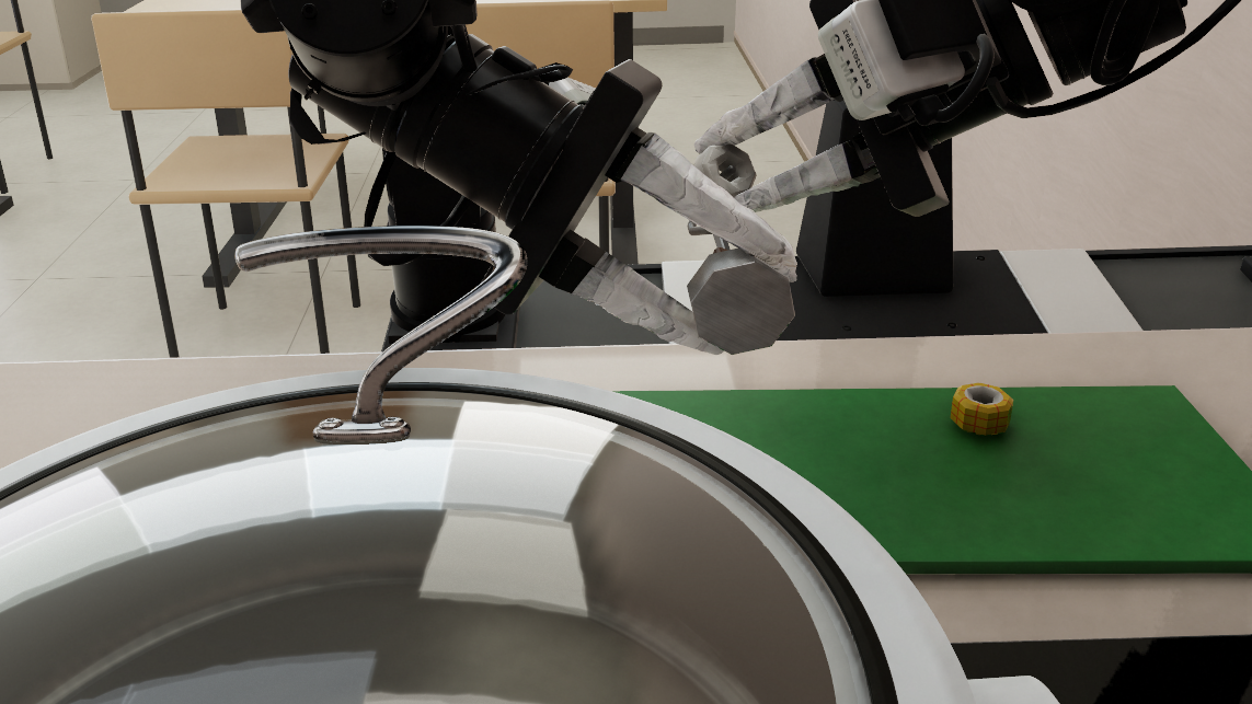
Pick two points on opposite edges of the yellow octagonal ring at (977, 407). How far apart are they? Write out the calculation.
True size ≈ 2.9 cm
Opposite edges: (952, 404), (1010, 413)
Apparent size = √((1010 − 952)² + (413 − 404)²) = 59 px
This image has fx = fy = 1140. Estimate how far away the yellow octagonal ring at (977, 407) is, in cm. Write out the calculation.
Distance = focal length × true size / apparent size = 1140 × 2.9 / 59 = 56.0 cm
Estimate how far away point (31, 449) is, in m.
0.625
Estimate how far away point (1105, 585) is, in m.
0.497
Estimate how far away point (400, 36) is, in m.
0.386
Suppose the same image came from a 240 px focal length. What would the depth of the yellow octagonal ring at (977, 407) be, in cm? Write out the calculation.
Distance = focal length × true size / apparent size = 240 × 2.9 / 59 = 11.8 cm
